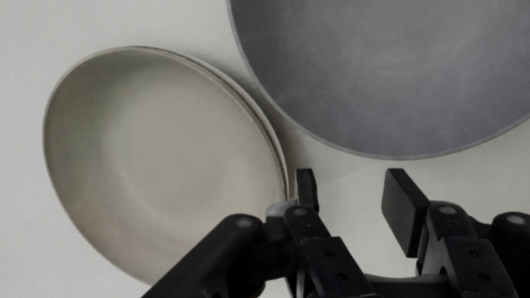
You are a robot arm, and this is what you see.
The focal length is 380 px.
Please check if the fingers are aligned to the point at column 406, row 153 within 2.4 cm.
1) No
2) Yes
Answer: 1
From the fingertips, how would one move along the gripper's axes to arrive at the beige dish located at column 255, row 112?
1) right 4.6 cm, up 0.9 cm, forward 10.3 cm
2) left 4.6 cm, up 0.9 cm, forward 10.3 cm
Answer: 2
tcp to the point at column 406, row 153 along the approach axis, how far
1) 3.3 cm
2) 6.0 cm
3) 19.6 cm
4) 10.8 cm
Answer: 1
